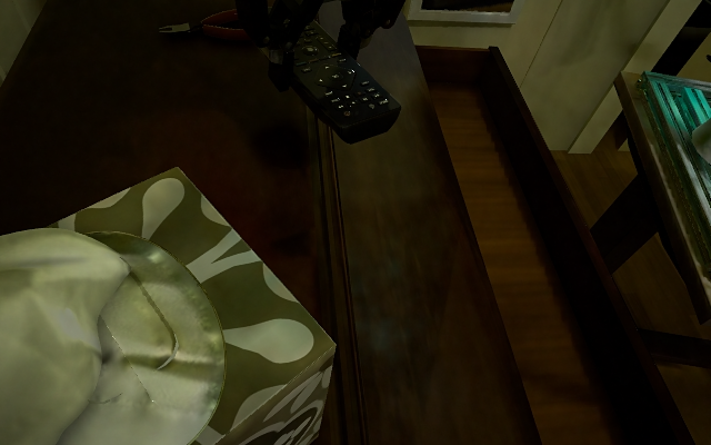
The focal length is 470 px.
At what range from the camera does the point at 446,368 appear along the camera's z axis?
40.6cm

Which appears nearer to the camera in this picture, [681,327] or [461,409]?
[461,409]

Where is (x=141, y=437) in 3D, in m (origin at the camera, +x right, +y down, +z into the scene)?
(-0.065, 0.066, 0.145)

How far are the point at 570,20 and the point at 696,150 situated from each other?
90.5cm

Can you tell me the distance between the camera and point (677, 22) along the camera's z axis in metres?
1.599

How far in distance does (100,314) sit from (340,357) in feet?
0.565

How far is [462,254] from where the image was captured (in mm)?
591

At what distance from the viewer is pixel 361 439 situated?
0.280m

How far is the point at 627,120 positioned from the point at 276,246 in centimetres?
93.8

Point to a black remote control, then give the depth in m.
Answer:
(321, 87), 0.345 m

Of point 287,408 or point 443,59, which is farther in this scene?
point 443,59

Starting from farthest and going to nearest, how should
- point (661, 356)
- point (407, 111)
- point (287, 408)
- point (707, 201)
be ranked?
point (661, 356) → point (707, 201) → point (407, 111) → point (287, 408)

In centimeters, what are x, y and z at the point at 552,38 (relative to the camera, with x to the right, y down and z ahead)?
(67.5, -63.0, 162.5)

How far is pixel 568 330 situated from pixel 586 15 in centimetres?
125.2

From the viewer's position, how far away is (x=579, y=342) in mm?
742

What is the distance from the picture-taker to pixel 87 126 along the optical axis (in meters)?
0.399

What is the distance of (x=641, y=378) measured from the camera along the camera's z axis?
2.068 ft

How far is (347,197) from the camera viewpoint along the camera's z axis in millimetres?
400
